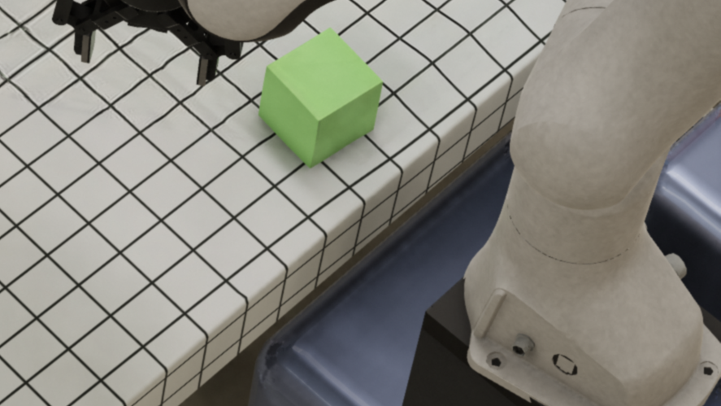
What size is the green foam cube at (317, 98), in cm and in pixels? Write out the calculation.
True size ≈ 9.9 cm
Endpoints: (278, 136), (361, 58)
Apparent size = √((361 − 278)² + (136 − 58)²) = 114 px
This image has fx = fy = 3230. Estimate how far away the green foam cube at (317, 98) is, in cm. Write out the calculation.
Depth = focal length × true size ÷ apparent size = 3230 × 9.9 ÷ 114 = 280.5 cm
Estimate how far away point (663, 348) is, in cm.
256.7
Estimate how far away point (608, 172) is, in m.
2.308
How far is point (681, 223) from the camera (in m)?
2.735
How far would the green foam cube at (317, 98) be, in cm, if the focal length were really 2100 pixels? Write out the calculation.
Depth = focal length × true size ÷ apparent size = 2100 × 9.9 ÷ 114 = 182.4 cm
